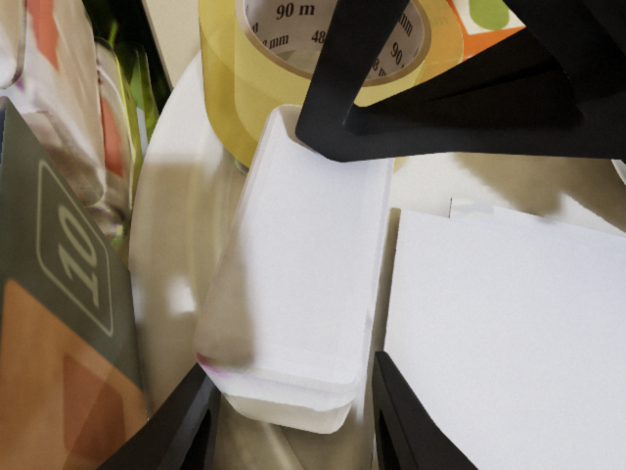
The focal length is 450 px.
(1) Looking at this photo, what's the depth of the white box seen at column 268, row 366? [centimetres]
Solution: It's 9.3 cm away.
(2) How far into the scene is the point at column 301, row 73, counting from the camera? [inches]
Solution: The point at column 301, row 73 sits about 6.4 in away.
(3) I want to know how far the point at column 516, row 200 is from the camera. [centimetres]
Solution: Around 20.5 cm.
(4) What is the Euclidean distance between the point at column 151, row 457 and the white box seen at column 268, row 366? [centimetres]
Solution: About 2.7 cm.
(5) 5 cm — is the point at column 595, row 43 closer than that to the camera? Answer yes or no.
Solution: No.
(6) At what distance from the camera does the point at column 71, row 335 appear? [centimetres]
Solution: The depth is 10.2 cm.
